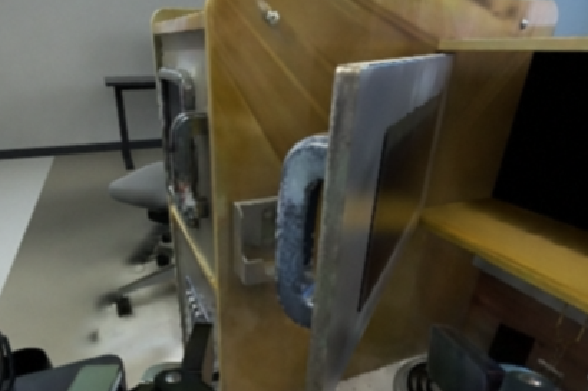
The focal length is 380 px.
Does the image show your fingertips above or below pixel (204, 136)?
Below.
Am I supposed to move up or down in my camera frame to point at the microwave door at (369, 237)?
Up.
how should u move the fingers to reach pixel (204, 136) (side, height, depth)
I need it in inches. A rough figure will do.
3 in to the left / 3 in up / 9 in forward.
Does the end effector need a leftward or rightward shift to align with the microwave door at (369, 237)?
Right.
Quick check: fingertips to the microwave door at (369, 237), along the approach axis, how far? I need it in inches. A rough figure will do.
2 in.
